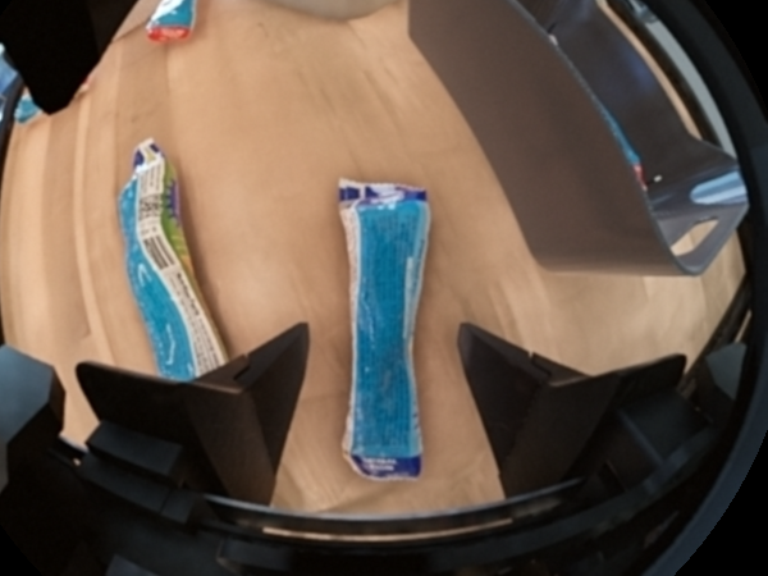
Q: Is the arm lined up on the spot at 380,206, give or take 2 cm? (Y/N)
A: N
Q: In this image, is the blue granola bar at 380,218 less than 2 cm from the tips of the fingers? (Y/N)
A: N
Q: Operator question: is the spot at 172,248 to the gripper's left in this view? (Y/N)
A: Y
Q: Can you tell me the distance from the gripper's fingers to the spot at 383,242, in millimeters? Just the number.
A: 36
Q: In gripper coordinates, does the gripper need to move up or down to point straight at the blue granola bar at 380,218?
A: up
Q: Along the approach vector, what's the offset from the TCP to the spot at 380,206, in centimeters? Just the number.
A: 2
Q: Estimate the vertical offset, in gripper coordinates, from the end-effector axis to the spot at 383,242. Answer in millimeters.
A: up 32
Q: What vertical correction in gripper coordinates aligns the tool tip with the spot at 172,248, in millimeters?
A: up 31
